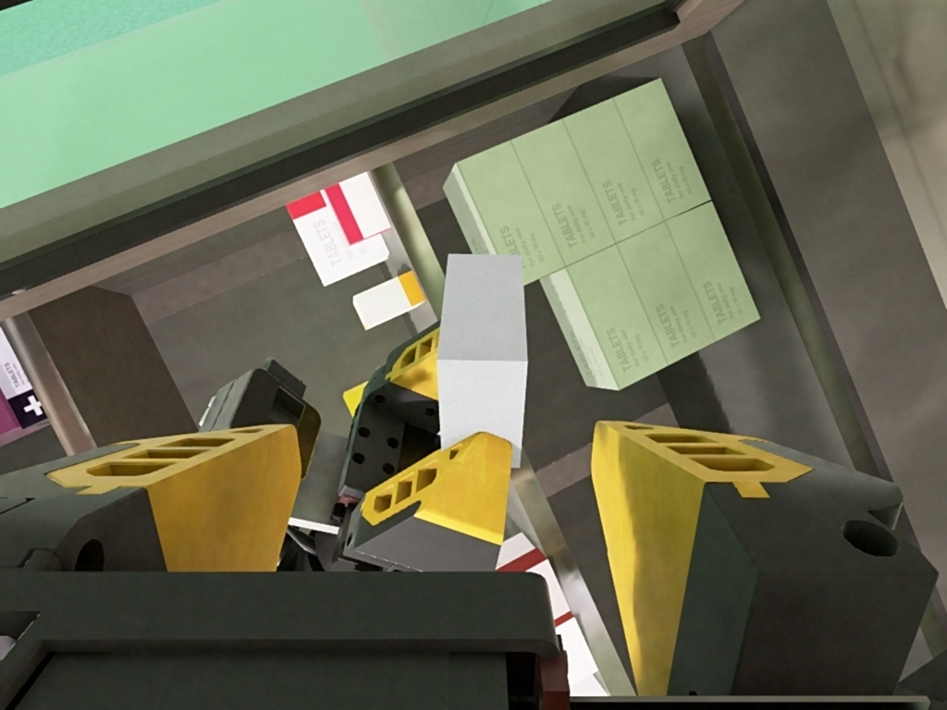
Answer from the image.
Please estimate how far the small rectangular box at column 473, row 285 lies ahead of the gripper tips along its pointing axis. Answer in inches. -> About 4.1 inches, forward only.
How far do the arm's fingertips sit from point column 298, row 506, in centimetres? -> Roughly 16.1 centimetres.
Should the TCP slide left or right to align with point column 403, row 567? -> Left, judging by the image.
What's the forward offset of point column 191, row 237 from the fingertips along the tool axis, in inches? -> Roughly 14.8 inches ahead of the tips.
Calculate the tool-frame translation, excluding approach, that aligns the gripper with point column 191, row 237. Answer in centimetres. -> Shift 22.0 centimetres left and 3.4 centimetres down.
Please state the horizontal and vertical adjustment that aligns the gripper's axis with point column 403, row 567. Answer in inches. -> It's 0.9 inches left and 4.0 inches down.
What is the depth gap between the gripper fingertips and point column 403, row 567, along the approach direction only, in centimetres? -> About 7.4 centimetres.
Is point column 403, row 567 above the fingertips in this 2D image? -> No.
